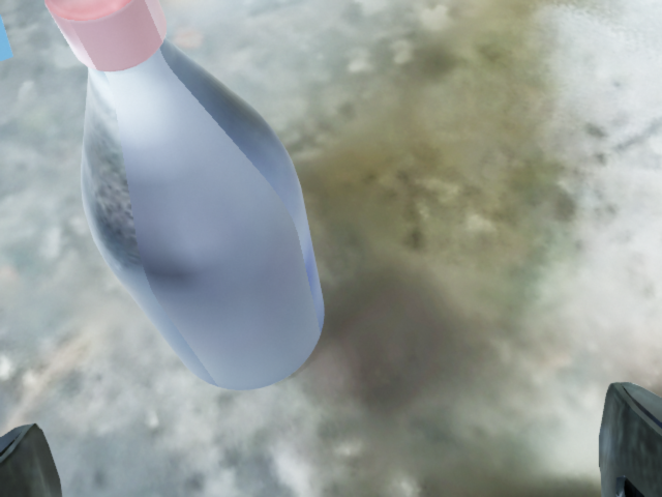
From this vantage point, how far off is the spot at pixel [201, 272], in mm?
193 millimetres
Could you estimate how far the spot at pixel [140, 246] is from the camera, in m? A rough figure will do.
0.19 metres
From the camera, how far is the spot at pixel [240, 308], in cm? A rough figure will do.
21 centimetres
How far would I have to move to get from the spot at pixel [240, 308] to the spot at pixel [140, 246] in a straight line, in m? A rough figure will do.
0.04 metres
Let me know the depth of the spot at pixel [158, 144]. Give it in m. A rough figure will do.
0.17 metres
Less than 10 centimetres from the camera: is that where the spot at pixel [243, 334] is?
No
